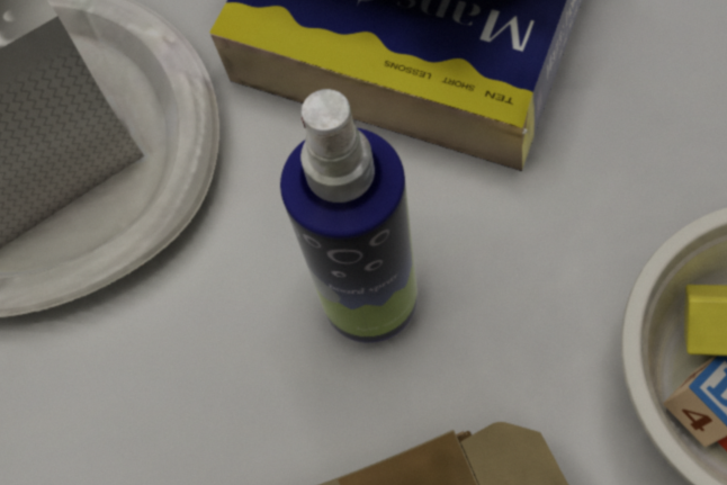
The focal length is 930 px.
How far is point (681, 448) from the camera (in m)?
0.402
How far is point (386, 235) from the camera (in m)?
0.383
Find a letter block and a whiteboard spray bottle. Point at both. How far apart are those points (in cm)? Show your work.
Letter block: pixel (725, 401), depth ≈ 43.2 cm
Whiteboard spray bottle: pixel (352, 275), depth ≈ 40.4 cm
Difference in the image plane ≈ 18.2 cm
Depth difference = 43.2 − 40.4 = 2.8 cm
Total distance = √(difference in the image plane² + depth difference²) = √(18.2² + 2.8²) = 18.4 cm
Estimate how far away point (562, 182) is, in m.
0.526
